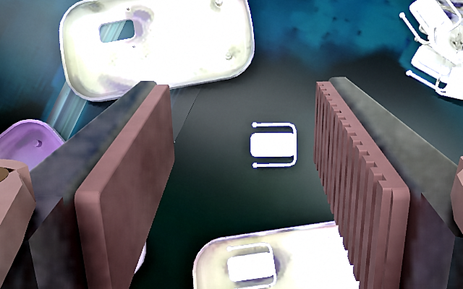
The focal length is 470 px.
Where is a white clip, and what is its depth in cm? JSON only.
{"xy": [282, 144], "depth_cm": 20.9}
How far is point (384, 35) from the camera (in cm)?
21.5
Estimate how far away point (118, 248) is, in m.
0.064
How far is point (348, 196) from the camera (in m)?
0.074
